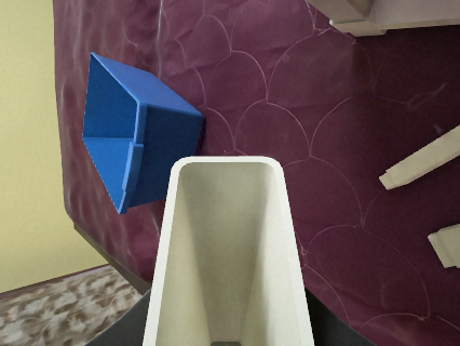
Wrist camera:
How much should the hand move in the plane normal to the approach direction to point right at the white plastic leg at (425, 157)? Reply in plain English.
It's 0.196 m to the right and 0.035 m down.
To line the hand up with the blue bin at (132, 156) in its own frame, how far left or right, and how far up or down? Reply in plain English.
In the gripper's own frame, pointing the fingers straight at the blue bin at (132, 156) calls for a shift of 0.159 m to the left and 0.101 m down.
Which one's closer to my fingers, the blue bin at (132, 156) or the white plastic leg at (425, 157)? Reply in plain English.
The white plastic leg — that one's closer.
